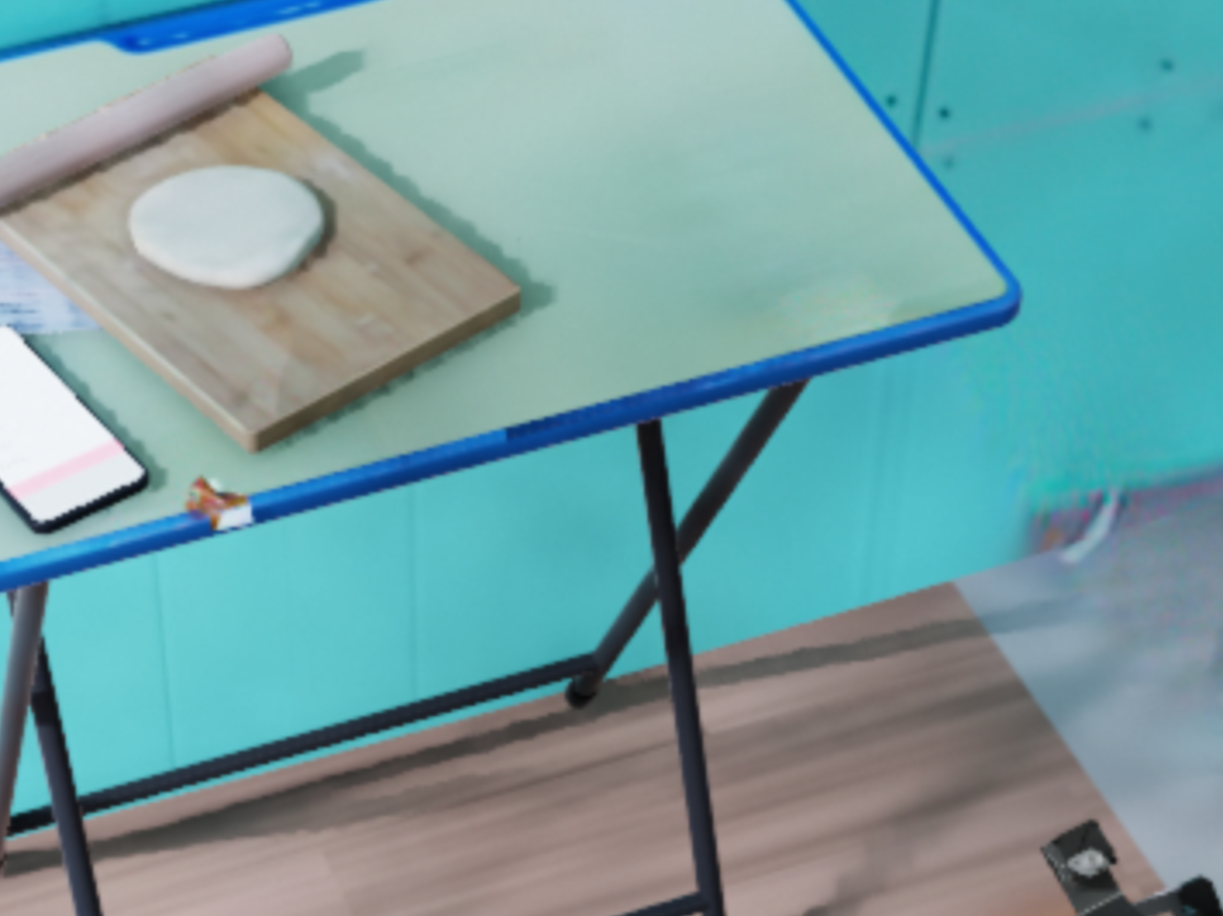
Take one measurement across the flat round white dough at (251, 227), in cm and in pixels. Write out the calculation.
Physical size ≈ 11.3 cm
Edges: (131, 227), (323, 227)
Apparent size = 323 - 131 = 192 px
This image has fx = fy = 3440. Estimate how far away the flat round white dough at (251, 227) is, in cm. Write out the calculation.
Depth = focal length × physical size / apparent size = 3440 × 11.3 / 192 = 202.5 cm
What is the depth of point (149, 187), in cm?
206.0
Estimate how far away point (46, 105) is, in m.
2.149
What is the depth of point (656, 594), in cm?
254.2
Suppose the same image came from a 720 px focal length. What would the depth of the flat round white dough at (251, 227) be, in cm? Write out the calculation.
Depth = focal length × physical size / apparent size = 720 × 11.3 / 192 = 42.4 cm
